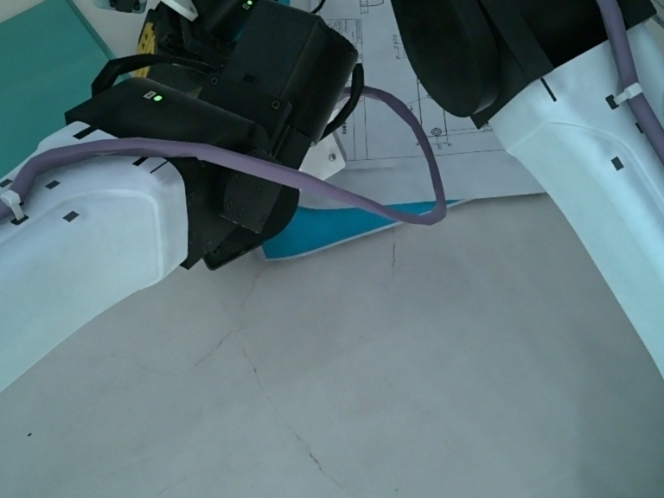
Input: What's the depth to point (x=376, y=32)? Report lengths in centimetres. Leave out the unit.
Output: 66.1
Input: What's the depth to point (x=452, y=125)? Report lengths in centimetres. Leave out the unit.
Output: 60.1
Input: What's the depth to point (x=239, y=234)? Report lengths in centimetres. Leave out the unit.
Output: 38.6
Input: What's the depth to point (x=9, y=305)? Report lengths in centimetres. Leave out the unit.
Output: 23.8
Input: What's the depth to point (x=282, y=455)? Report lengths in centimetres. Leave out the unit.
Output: 47.6
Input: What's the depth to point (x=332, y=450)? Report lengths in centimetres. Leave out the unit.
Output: 47.5
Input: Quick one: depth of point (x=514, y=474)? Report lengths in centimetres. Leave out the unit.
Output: 45.9
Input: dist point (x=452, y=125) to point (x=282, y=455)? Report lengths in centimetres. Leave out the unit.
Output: 30.2
